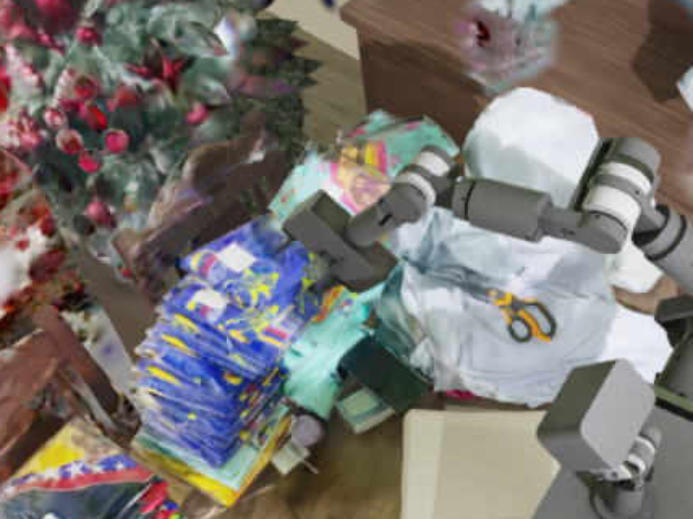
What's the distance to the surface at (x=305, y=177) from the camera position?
about 1.74 m

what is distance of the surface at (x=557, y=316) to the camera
about 1.73 m

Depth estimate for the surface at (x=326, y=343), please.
about 1.70 m

